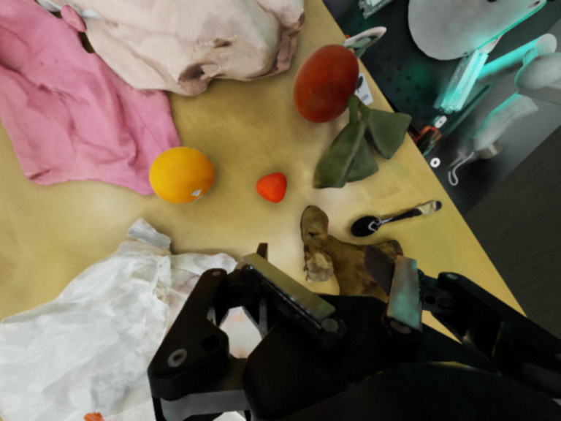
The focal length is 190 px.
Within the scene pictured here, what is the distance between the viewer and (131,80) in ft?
0.760

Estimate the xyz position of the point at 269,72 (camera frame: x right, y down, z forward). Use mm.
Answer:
(-13, -174, 233)

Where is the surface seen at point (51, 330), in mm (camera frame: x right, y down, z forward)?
(-253, 133, 205)

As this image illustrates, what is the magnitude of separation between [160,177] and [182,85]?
119mm

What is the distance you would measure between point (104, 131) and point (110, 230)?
14.6cm

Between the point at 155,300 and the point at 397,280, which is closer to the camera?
the point at 397,280

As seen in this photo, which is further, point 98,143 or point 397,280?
point 98,143

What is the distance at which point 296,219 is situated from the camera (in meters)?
0.298

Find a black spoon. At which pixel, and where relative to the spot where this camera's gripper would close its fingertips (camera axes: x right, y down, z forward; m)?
(361, 229), offset (0.101, -0.004, 0.132)

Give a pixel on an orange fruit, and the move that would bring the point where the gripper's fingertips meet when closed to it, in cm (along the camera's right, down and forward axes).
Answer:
[174, 171], offset (-14.7, -7.8, 3.6)

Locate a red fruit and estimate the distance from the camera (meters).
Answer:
(266,186), 0.244 meters

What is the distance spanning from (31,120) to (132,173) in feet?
0.446

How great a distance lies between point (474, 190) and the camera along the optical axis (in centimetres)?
38.7

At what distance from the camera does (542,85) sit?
235 millimetres

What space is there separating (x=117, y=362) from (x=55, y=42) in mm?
396

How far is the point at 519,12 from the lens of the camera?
0.238 metres

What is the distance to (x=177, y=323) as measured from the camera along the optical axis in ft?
0.233

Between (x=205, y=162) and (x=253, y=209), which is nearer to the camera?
(x=205, y=162)

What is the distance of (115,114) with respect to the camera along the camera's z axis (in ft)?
0.775

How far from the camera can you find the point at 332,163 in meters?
0.247
